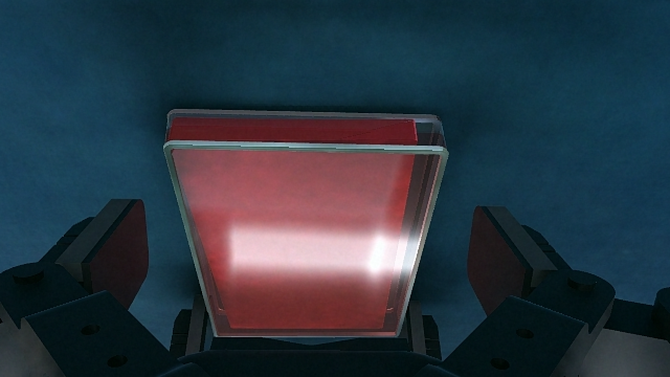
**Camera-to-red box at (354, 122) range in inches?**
6.0

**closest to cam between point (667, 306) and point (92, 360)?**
point (92, 360)

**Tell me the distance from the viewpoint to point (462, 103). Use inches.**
6.0

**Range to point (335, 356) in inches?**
3.3

